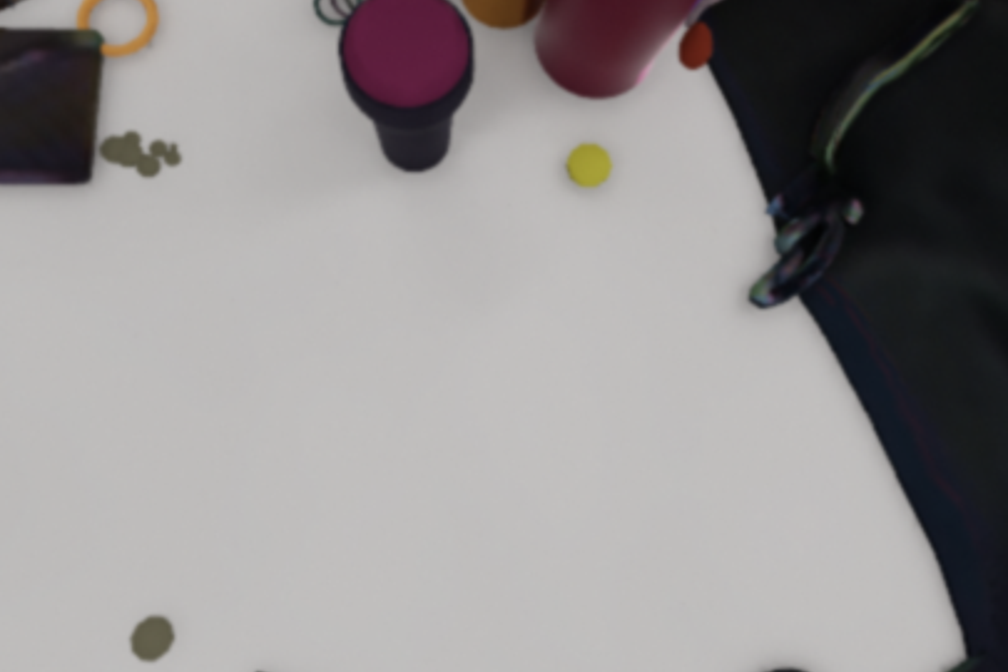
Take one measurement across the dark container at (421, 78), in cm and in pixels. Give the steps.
Real span ~ 4.9 cm
Endpoints: (343, 78), (472, 78)
Span in the image = 472 - 343 = 129 px
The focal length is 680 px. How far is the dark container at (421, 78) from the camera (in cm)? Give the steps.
Depth = focal length * real span / span in the image = 680 * 4.9 / 129 = 25.8 cm
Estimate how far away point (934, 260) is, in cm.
35.9
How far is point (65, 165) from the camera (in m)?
0.349
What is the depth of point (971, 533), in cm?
33.3
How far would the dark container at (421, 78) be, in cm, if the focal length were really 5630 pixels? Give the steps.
Depth = focal length * real span / span in the image = 5630 * 4.9 / 129 = 213.9 cm
